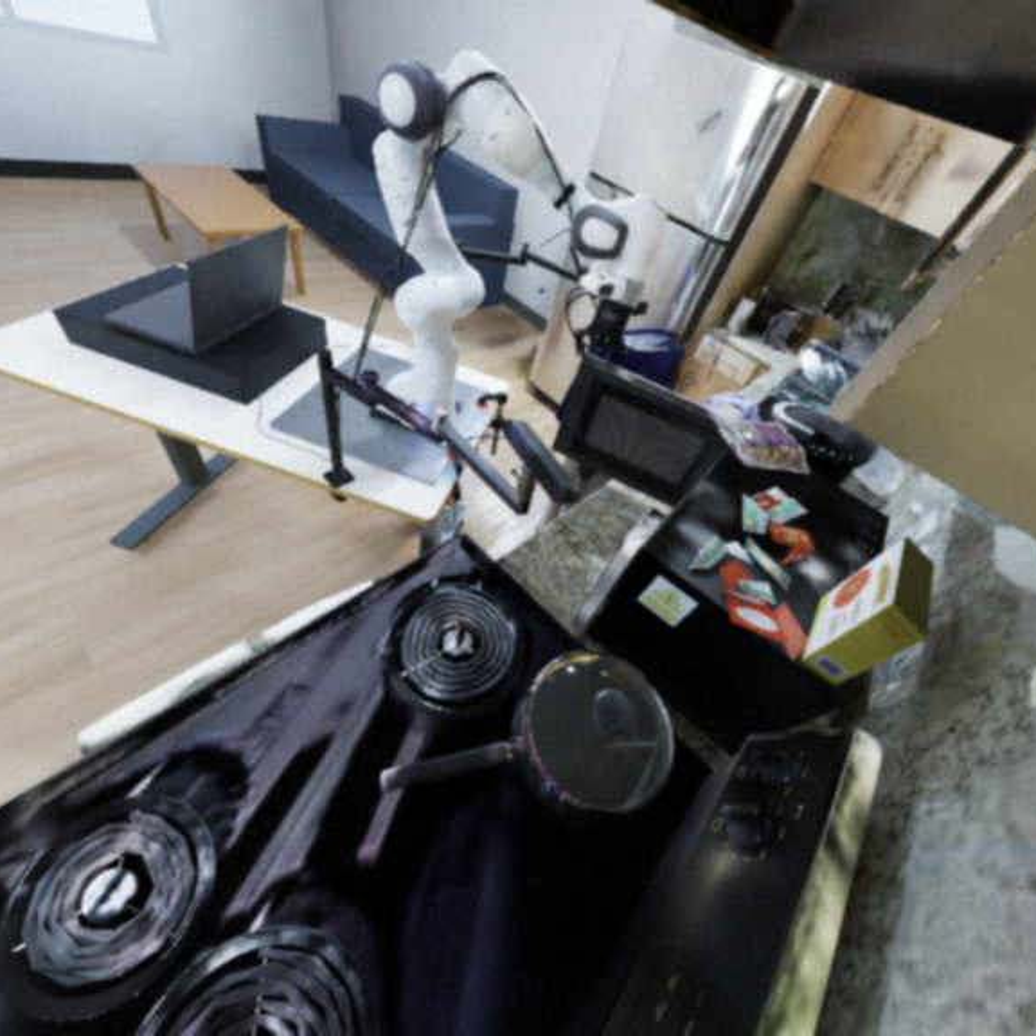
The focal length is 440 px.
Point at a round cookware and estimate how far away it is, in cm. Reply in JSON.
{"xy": [605, 714], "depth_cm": 54.0}
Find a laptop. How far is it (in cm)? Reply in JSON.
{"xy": [241, 299], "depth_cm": 115.0}
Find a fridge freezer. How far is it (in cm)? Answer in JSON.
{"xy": [666, 92], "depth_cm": 172.7}
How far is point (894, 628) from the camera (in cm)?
47.9
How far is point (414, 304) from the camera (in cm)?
93.7
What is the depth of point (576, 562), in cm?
96.2
